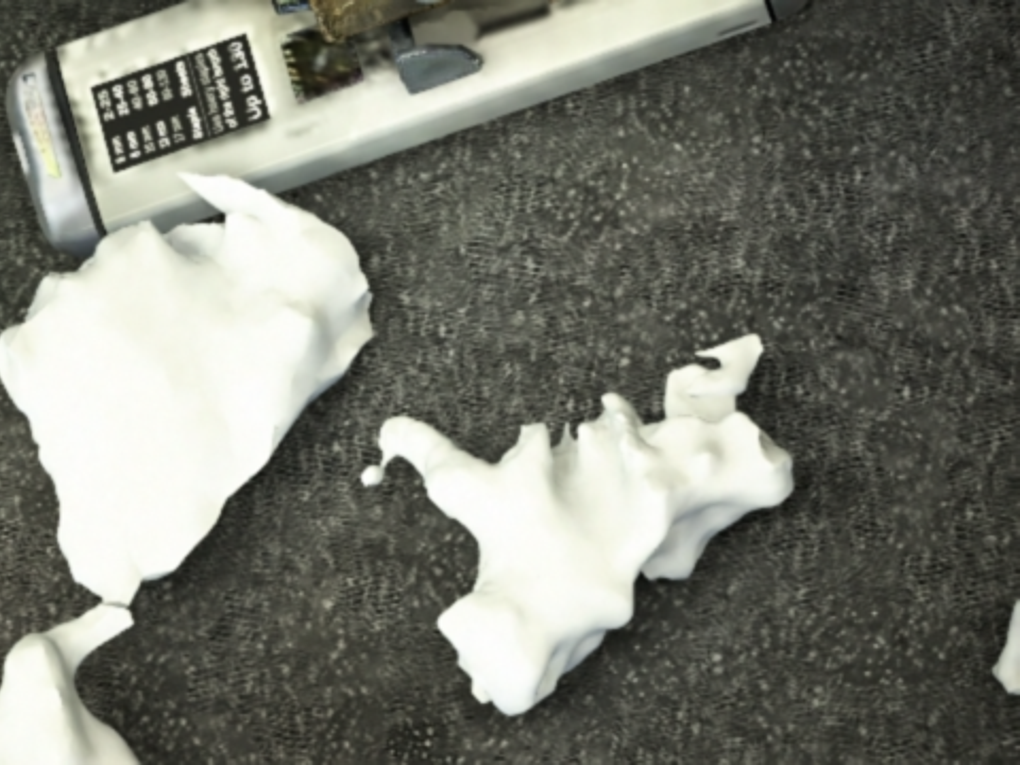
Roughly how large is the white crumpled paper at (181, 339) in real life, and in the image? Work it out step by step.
Real size ≈ 14.3 cm
Opposite edges: (55, 487), (297, 206)
Size in the image = √((297 − 55)² + (487 − 206)²) = 371 px
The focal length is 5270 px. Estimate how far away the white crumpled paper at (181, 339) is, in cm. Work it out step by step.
Depth = focal length × real size / size in the image = 5270 × 14.3 / 371 = 203.1 cm
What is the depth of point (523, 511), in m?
1.87
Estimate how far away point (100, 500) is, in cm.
192.1
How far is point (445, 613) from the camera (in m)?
1.86
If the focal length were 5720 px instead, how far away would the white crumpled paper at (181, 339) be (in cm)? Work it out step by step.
Depth = focal length × real size / size in the image = 5720 × 14.3 / 371 = 220.5 cm
